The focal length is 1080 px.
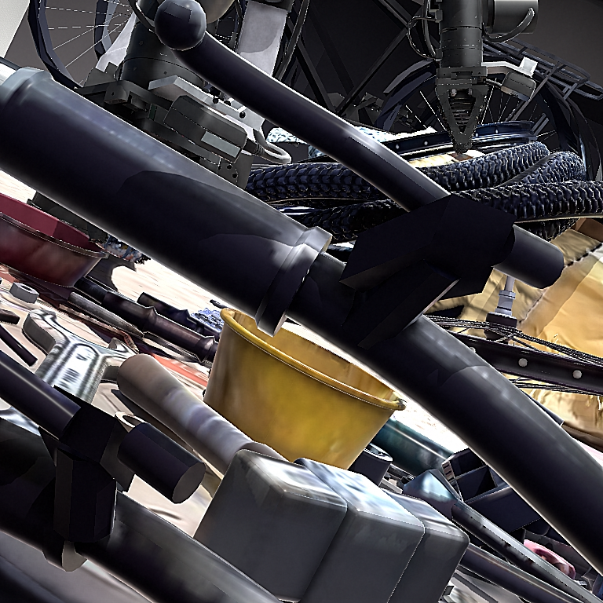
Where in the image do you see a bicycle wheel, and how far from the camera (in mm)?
(498, 334), 1209 mm

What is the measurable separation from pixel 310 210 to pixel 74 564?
1923 millimetres

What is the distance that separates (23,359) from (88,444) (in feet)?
0.58

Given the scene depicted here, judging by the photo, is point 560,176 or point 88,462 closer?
point 88,462

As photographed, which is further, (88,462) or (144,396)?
(144,396)

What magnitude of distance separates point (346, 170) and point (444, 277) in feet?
4.37

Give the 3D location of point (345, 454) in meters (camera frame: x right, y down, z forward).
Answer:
(0.024, 0.084, 0.591)

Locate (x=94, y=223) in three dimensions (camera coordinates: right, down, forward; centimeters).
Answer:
(-6.1, -2.3, 31.6)

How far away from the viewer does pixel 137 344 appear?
0.76 metres

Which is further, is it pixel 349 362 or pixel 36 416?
pixel 349 362

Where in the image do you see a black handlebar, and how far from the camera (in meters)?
(69, 473), 0.300 meters

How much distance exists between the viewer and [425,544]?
452 mm

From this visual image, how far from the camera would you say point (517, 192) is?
1.60 m

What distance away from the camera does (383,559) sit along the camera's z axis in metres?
0.43

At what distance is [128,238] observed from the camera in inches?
12.29

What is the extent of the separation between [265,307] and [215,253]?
0.81 inches

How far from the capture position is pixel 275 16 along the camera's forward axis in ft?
4.61

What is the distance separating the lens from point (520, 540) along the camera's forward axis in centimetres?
63.2

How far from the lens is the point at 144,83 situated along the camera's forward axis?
2.385ft
